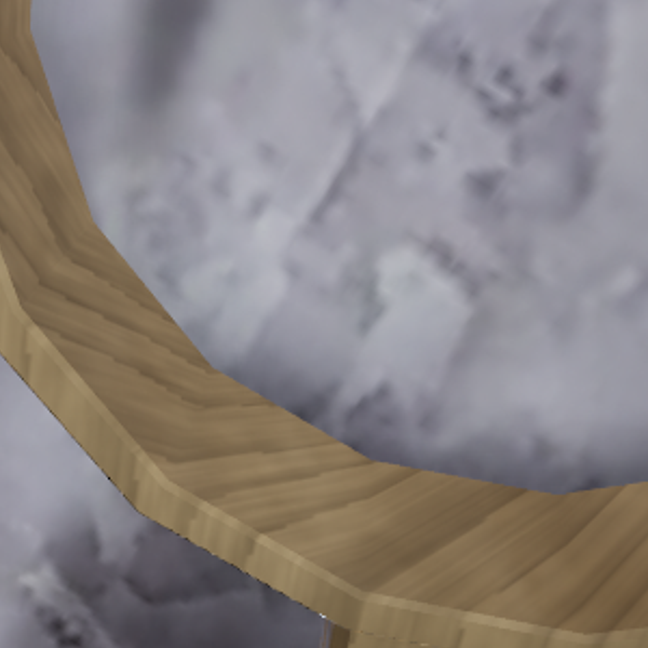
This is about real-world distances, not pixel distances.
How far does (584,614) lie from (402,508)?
14 millimetres

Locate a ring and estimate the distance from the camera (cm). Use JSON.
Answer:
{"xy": [618, 579], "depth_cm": 7.2}

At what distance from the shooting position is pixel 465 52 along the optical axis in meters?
0.093

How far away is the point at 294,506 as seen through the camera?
7.1 cm

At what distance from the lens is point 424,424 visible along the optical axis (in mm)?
108

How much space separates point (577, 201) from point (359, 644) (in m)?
0.046

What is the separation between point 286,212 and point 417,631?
4.5cm

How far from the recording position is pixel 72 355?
0.209 feet

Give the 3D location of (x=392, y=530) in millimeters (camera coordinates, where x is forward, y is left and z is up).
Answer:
(74, -4, -14)

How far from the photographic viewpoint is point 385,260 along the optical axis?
0.333 feet

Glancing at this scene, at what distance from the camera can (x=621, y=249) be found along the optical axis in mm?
98

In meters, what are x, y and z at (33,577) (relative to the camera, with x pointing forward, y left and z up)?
(0.123, 0.033, -0.028)

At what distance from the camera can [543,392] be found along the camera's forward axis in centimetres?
10.4

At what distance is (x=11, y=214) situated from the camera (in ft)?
0.206
